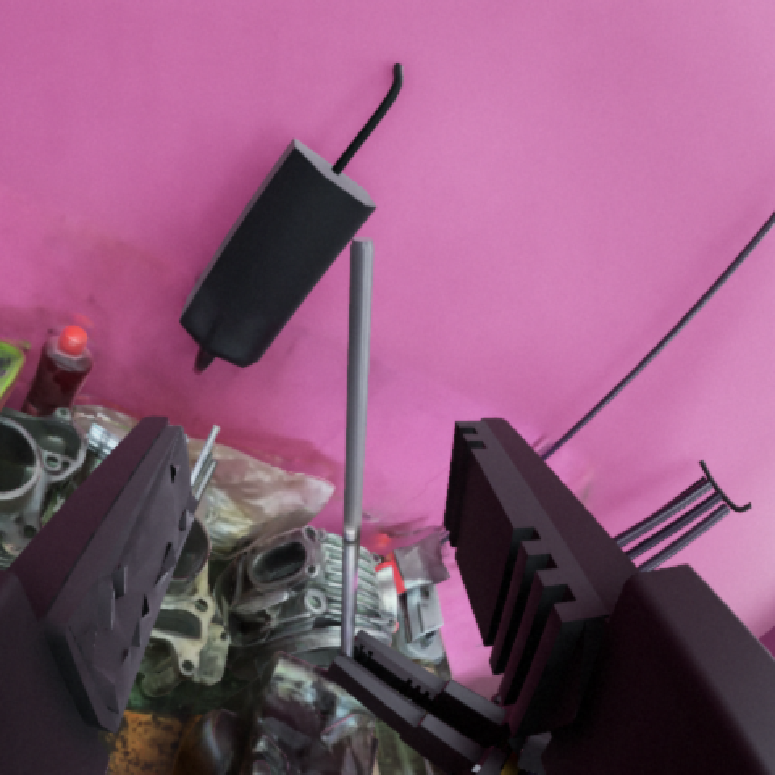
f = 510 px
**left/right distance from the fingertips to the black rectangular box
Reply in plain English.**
Approximately 0.013 meters left.

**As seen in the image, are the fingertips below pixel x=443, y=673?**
No.

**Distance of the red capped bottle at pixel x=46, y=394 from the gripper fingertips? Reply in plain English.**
Looks like 0.334 meters.

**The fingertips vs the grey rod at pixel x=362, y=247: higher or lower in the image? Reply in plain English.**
In the image, the fingertips appear lower than the grey rod at pixel x=362, y=247.

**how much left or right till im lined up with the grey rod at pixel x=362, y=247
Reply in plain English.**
Close to 0.007 meters right.

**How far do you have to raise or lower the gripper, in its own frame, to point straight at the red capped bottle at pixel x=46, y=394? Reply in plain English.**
Shift 0.082 meters down.

